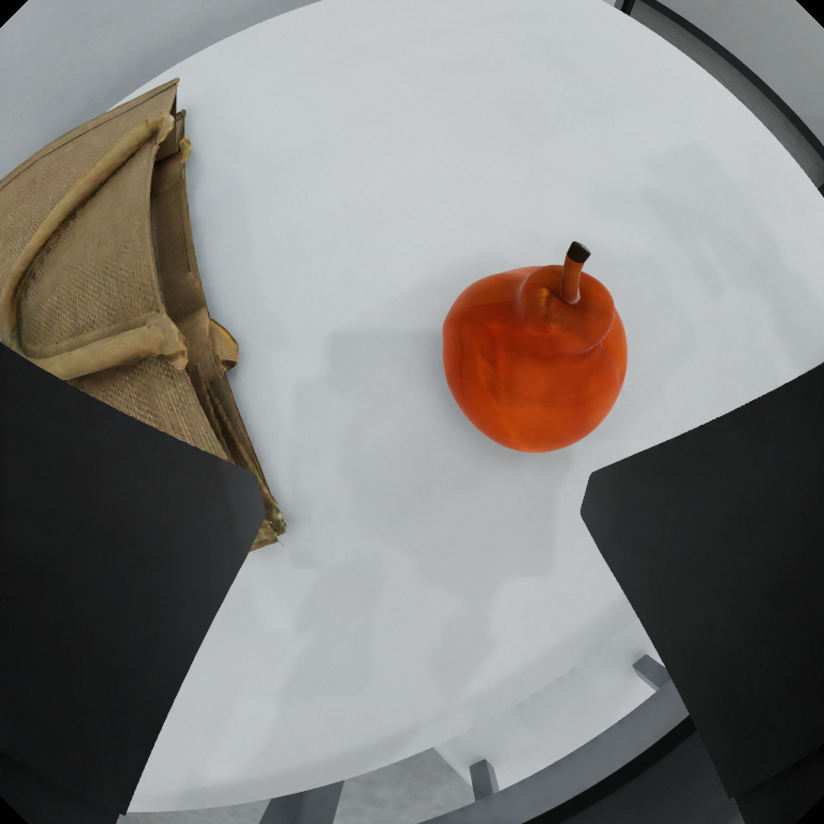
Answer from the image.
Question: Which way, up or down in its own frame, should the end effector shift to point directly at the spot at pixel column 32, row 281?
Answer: up

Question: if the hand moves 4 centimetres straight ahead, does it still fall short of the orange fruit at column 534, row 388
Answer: yes

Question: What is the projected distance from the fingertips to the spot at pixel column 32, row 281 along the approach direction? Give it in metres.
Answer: 0.119

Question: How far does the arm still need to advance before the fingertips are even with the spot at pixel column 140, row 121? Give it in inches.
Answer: 7.6

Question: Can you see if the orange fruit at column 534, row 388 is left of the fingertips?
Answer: no

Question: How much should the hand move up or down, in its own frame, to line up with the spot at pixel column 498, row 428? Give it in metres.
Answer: 0.017 down

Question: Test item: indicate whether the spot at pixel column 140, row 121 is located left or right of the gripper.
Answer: left

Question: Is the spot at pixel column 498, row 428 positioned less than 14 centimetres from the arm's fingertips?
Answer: yes

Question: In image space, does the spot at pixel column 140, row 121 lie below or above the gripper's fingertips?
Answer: above

